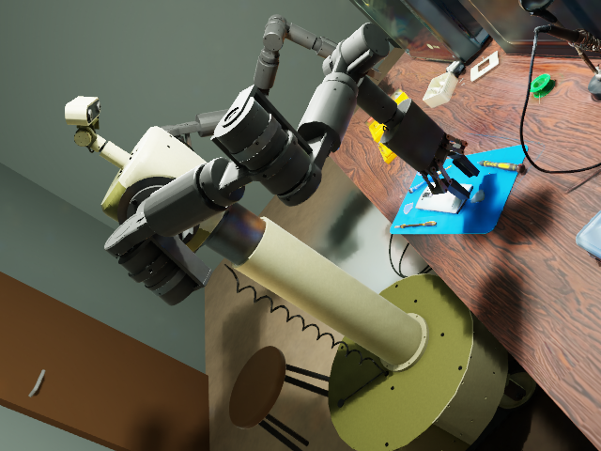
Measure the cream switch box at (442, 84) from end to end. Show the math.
True span ≈ 10.2 cm
Endpoints: (431, 107), (450, 71)
Apparent span = √((450 − 431)² + (107 − 71)²) = 41 px
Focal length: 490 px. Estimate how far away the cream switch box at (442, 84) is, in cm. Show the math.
Depth = focal length × true span ÷ apparent span = 490 × 10.2 ÷ 41 = 121.9 cm
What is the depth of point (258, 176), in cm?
59.9
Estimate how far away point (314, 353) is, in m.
2.497
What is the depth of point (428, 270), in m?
2.140
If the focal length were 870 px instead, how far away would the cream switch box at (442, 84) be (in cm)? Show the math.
Depth = focal length × true span ÷ apparent span = 870 × 10.2 ÷ 41 = 216.4 cm
